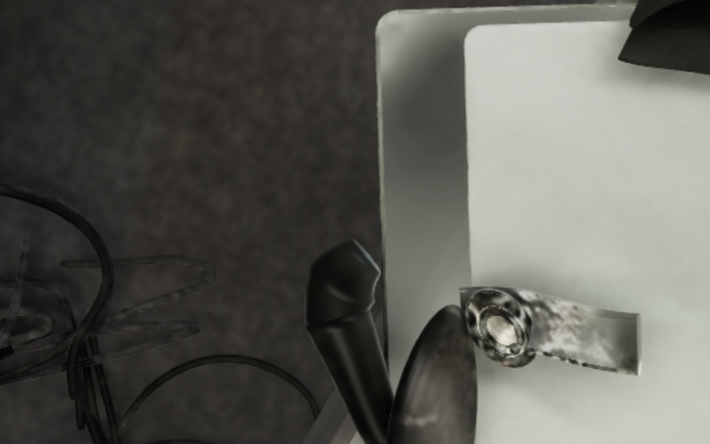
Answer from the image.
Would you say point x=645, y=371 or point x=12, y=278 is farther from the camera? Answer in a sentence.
Point x=12, y=278 is deeper.

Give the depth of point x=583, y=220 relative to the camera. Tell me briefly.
Maybe 0.150 m.

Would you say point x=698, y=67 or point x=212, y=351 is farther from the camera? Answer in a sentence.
Point x=212, y=351 is deeper.

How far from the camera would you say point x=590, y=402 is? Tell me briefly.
Roughly 0.152 m from the viewpoint.

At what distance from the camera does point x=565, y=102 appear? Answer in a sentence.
The depth is 0.150 m.

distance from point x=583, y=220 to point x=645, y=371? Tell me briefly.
Close to 0.023 m.

